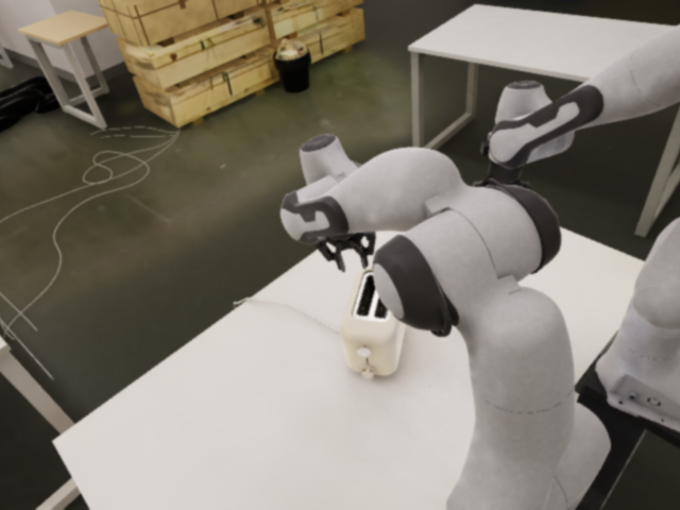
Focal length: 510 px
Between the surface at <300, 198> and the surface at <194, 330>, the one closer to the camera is the surface at <300, 198>.
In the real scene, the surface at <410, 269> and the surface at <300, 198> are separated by 40.0cm, point to point.
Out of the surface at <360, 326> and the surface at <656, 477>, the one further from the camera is the surface at <656, 477>.
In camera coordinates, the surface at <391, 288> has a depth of 53.2cm.
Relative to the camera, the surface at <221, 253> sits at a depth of 285.7cm.
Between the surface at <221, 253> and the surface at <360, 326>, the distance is 184.9cm.
